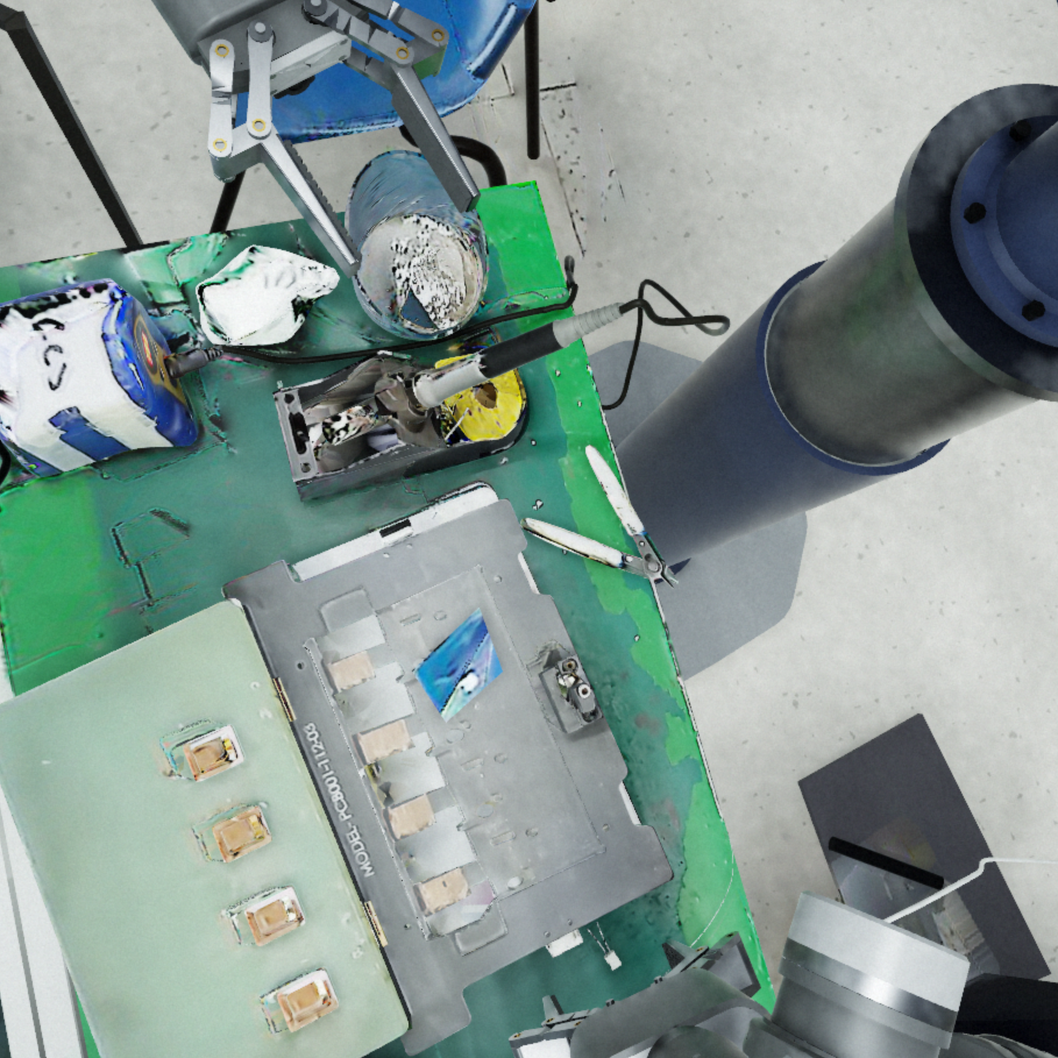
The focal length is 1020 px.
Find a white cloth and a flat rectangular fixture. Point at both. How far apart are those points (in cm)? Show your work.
White cloth: pixel (241, 314), depth ~ 71.0 cm
Flat rectangular fixture: pixel (245, 781), depth ~ 55.5 cm
Gap in the image plane ~ 28.0 cm
Depth gap = 71.0 - 55.5 = 15.5 cm
Straight-line distance = sqrt(gap in the image plane**2 + depth gap**2) = sqrt(28.0**2 + 15.5**2) = 32.0 cm
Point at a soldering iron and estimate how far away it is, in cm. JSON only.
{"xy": [499, 359], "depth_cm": 62.7}
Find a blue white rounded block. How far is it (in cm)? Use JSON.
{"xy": [58, 353], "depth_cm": 61.4}
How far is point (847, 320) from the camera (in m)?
0.660
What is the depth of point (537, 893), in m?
0.589
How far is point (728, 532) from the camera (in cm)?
107.8
